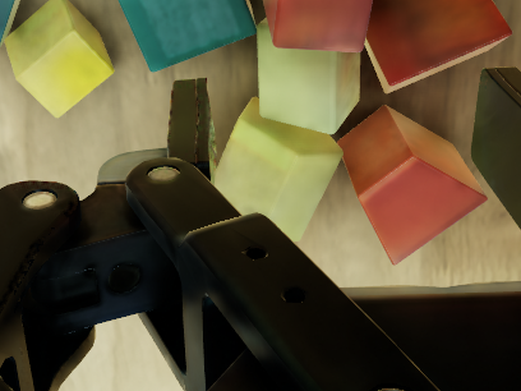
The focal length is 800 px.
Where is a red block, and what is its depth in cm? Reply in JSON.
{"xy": [418, 196], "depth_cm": 27.0}
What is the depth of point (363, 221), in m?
0.323
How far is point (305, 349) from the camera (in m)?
0.081
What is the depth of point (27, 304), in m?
0.121
